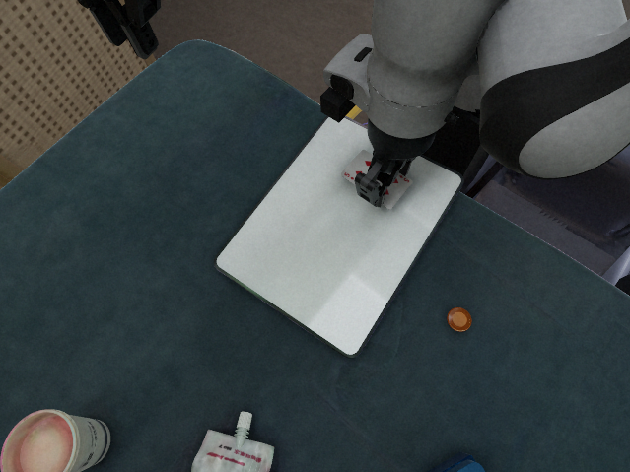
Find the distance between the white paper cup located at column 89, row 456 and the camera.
About 43.2 centimetres.
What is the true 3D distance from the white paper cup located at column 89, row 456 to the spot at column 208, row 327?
About 18.1 centimetres.
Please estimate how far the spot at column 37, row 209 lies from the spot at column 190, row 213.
About 23.3 centimetres.
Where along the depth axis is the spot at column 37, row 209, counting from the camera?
About 60.6 centimetres.
